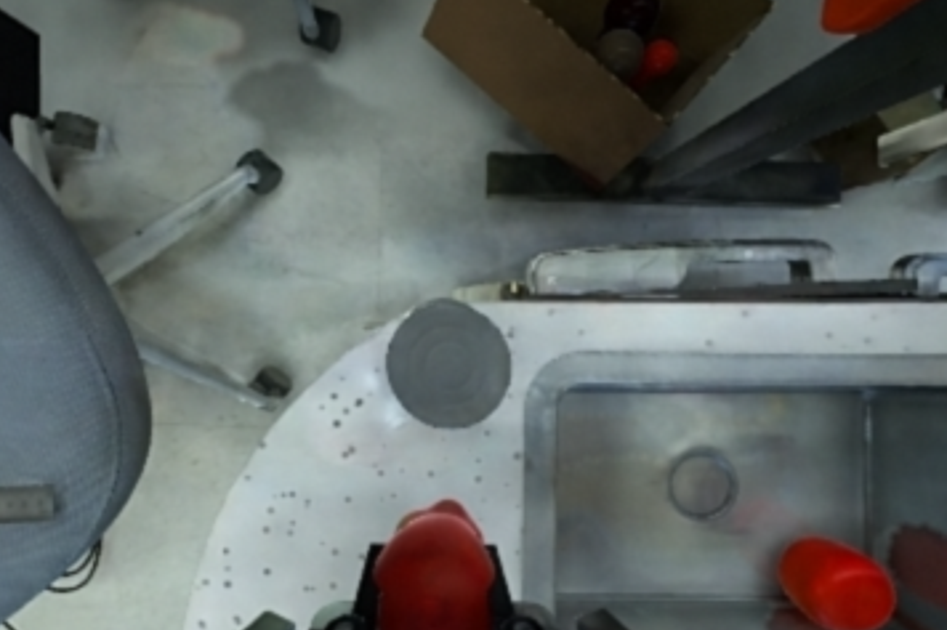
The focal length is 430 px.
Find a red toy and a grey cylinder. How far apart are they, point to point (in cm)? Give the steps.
Red toy: at (450, 575), depth ≈ 12.7 cm
Grey cylinder: at (432, 365), depth ≈ 14.6 cm
Gap across the image ≈ 5.8 cm
Depth gap = 14.6 − 12.7 = 1.9 cm
Total distance = √(gap across the image² + depth gap²) = √(5.8² + 1.9²) = 6.1 cm
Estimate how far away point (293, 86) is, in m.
0.771
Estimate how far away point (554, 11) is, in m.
0.770
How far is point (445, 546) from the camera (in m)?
0.132
